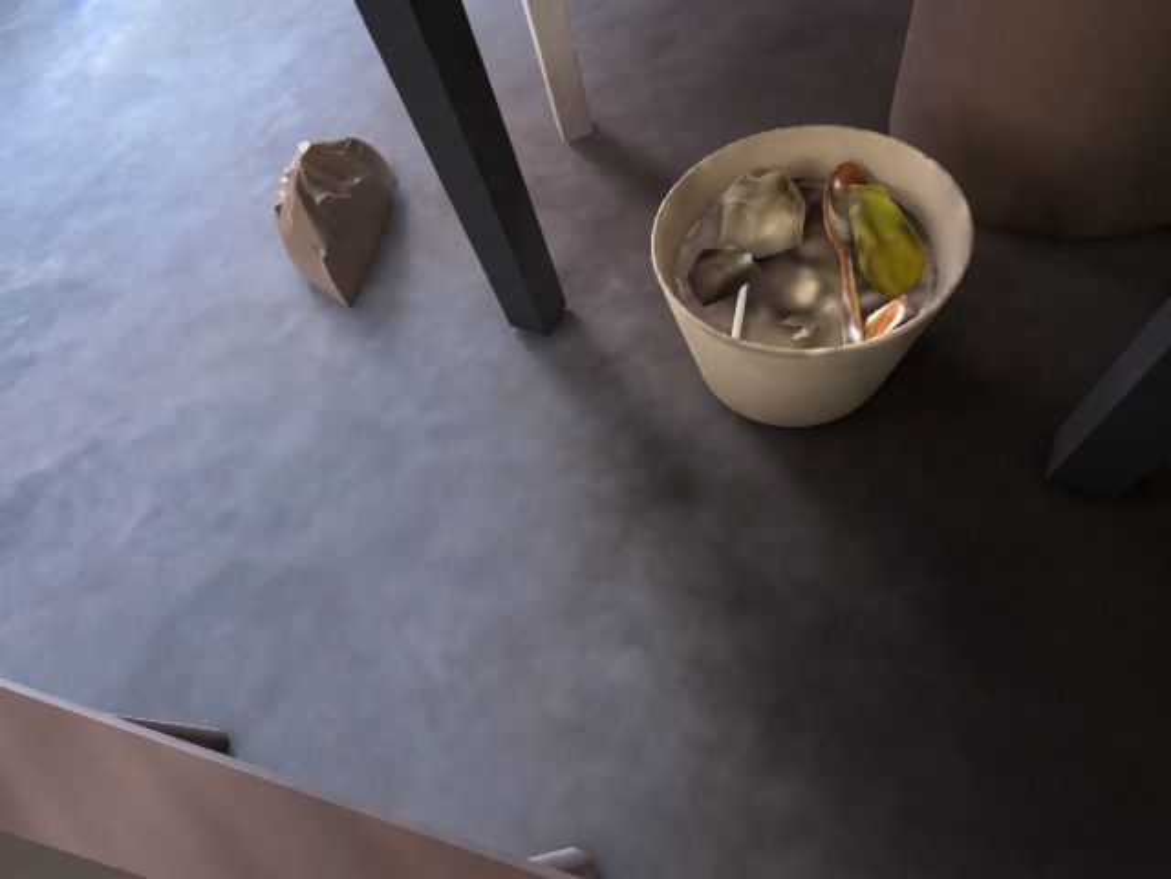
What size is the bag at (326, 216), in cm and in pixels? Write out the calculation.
Actual span ≈ 17.2 cm
Endpoints: (303, 276), (357, 139)
Span in the image = √((357 − 303)² + (276 − 139)²) = 147 px
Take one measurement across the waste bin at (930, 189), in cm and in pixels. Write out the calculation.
Actual span ≈ 22.1 cm
Endpoints: (704, 379), (892, 137)
Span in the image = √((892 − 704)² + (379 − 137)²) = 306 px
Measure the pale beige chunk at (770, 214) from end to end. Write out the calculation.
Actual span ≈ 6.7 cm
Endpoints: (713, 221), (804, 210)
Span in the image = √((804 − 713)² + (221 − 210)²) = 92 px
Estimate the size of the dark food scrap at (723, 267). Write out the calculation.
Actual span ≈ 4.9 cm
Endpoints: (693, 294), (742, 252)
Span in the image = √((742 − 693)² + (294 − 252)²) = 65 px
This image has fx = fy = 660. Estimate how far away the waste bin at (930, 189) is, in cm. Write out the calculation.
Distance from the camera = focal length × actual span ÷ span in the image = 660 × 22.1 ÷ 306 = 47.7 cm
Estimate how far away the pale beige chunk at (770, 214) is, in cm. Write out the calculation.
Distance from the camera = focal length × actual span ÷ span in the image = 660 × 6.7 ÷ 92 = 48.1 cm
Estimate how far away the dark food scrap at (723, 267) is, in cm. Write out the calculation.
Distance from the camera = focal length × actual span ÷ span in the image = 660 × 4.9 ÷ 65 = 49.8 cm
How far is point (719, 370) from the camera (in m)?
0.491
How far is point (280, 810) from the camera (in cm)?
23.8
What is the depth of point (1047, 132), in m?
0.506
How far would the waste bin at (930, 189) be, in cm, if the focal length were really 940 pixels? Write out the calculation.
Distance from the camera = focal length × actual span ÷ span in the image = 940 × 22.1 ÷ 306 = 67.9 cm
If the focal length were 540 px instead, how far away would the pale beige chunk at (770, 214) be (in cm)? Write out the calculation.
Distance from the camera = focal length × actual span ÷ span in the image = 540 × 6.7 ÷ 92 = 39.3 cm
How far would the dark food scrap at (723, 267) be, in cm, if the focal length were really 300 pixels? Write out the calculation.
Distance from the camera = focal length × actual span ÷ span in the image = 300 × 4.9 ÷ 65 = 22.6 cm
